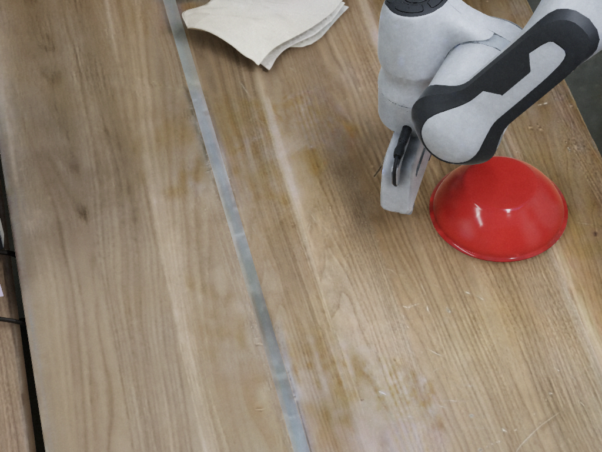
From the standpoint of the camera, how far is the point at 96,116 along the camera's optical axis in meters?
2.208

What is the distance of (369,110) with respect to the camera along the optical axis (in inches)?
86.84

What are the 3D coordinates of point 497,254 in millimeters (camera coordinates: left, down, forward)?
(-231, 33, 2028)

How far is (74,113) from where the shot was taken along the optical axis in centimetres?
221.3

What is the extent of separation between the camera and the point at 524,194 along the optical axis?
80.08 inches

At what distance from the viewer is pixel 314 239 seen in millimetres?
2060

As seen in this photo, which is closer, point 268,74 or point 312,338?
point 312,338

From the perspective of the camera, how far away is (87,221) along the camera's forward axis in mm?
2087

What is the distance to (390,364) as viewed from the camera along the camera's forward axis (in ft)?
6.343

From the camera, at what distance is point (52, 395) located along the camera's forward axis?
6.276ft

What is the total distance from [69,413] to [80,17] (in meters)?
0.658

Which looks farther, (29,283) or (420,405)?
(29,283)

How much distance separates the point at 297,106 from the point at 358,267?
0.923ft

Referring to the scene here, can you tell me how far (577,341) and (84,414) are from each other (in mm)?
557

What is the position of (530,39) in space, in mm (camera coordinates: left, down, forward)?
(-228, -185, 1720)

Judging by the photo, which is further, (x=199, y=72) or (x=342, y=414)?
(x=199, y=72)

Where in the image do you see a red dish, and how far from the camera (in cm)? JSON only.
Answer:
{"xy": [486, 206], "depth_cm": 202.3}

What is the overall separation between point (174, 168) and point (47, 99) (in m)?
0.211
